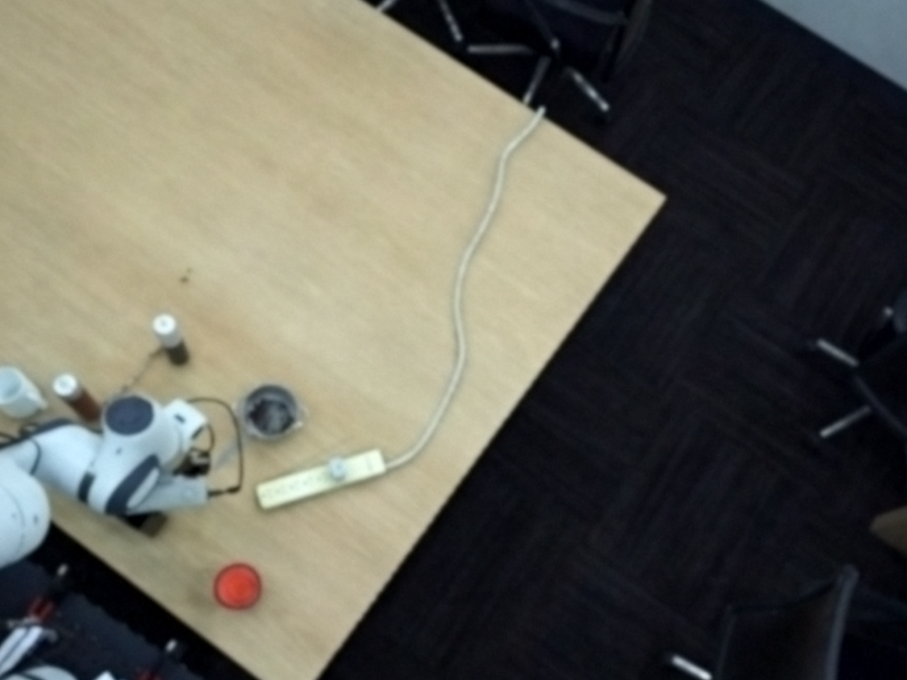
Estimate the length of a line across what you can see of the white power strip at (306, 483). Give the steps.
Actual size ≈ 26.6 cm
Endpoints: (259, 498), (382, 461)
Apparent size = √((382 − 259)² + (498 − 461)²) = 128 px
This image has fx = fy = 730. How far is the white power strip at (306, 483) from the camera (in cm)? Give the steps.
Depth = focal length × actual size / apparent size = 730 × 26.6 / 128 = 151.7 cm
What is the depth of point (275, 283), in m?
1.698
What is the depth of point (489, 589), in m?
2.274
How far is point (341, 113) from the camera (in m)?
1.877
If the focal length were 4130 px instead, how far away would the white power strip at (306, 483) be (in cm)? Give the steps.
Depth = focal length × actual size / apparent size = 4130 × 26.6 / 128 = 858.3 cm
